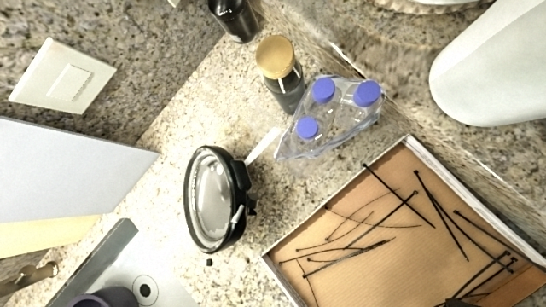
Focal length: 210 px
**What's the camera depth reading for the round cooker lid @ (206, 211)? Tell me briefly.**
That's 48.6 cm.

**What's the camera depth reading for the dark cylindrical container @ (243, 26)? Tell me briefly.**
That's 45.3 cm.

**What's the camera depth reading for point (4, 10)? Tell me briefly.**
That's 24.8 cm.

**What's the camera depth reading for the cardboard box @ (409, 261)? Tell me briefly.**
That's 42.4 cm.

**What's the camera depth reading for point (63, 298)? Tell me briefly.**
That's 68.5 cm.

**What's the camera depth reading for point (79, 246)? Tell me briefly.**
That's 60.8 cm.

